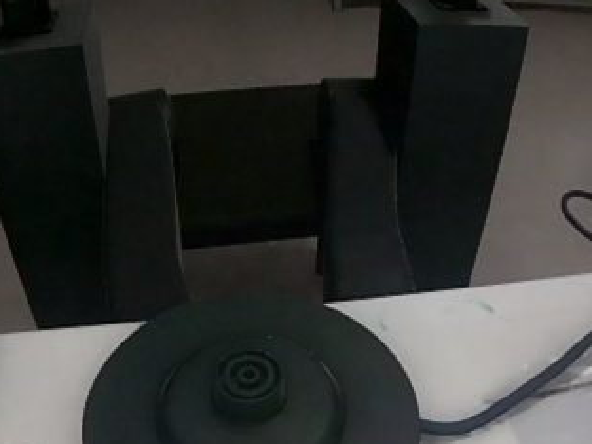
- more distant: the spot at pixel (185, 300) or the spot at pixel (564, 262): The spot at pixel (564, 262)
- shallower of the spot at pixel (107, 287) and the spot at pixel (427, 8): The spot at pixel (107, 287)
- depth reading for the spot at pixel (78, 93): 0.674 m
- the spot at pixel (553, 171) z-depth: 1.848 m
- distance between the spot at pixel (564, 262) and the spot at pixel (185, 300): 1.189 m
